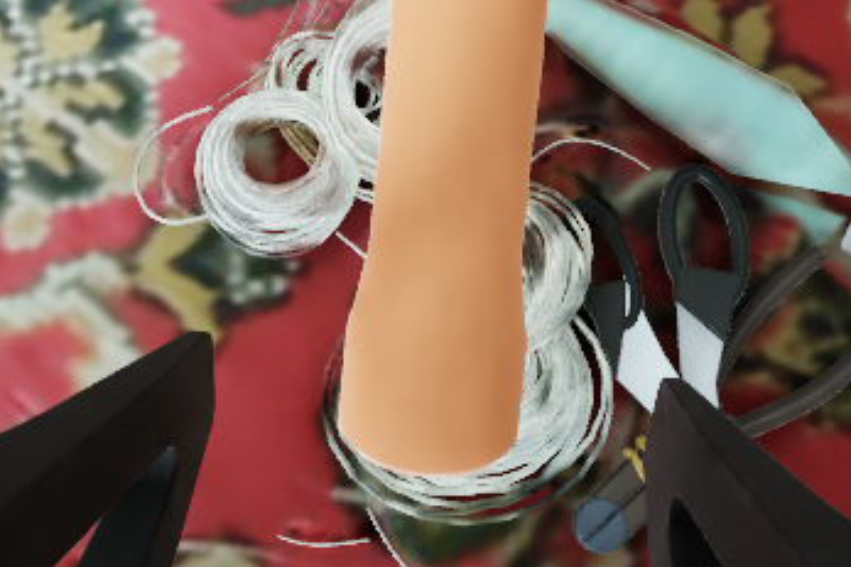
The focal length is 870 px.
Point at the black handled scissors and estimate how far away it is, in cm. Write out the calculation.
Position in the image: (697, 322)
Edges: (672, 290), (747, 278)
Size in pixels = sqrt((747 - 672)^2 + (290 - 278)^2) = 76 px
Real size ≈ 2.0 cm
Depth = focal length * real size / size in pixels = 870 * 2.0 / 76 = 22.9 cm
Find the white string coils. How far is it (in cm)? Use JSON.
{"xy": [339, 119], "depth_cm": 23.0}
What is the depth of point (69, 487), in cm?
7.4
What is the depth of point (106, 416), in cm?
8.1
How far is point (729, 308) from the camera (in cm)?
22.5
